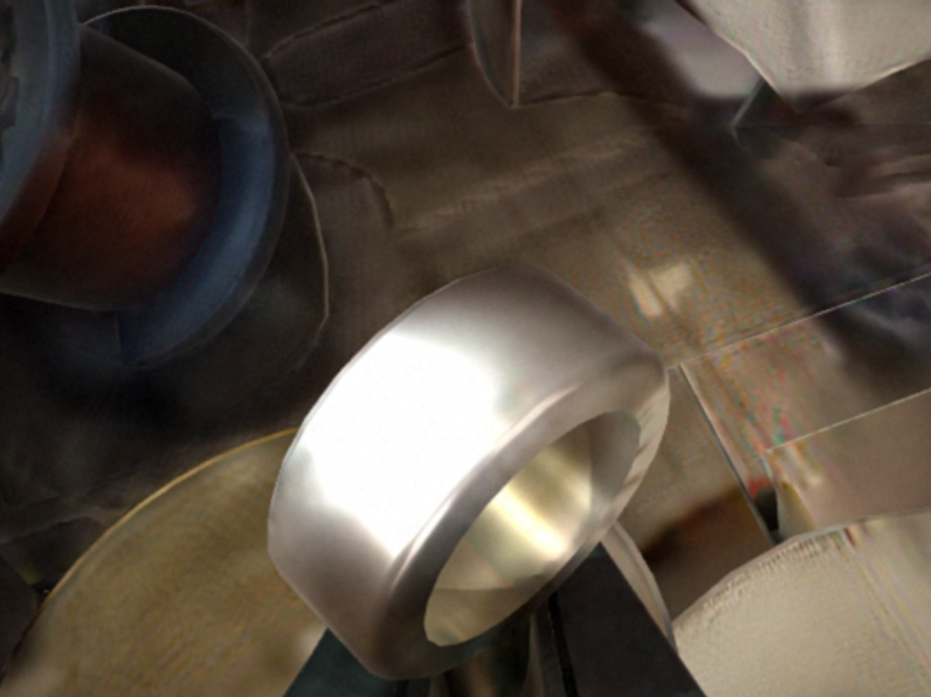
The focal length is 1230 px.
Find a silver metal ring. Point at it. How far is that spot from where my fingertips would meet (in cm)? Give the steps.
Where the fingertips would meet: pixel (478, 583), depth ≈ 10.1 cm
Silver metal ring: pixel (430, 448), depth ≈ 5.9 cm
Forward = object depth - fingertip depth = 5.9 - 10.1 = -4.2 cm
Right of the fingertips ≈ -0.3 cm
Down from the fingertips ≈ -1.4 cm
Distance = √(forward² + right² + down²) = √((-4.2)² + (-0.3)² + (-1.4)²) = 4.4 cm
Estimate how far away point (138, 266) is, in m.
0.479
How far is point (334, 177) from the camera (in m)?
0.598
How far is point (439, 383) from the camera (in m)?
0.061
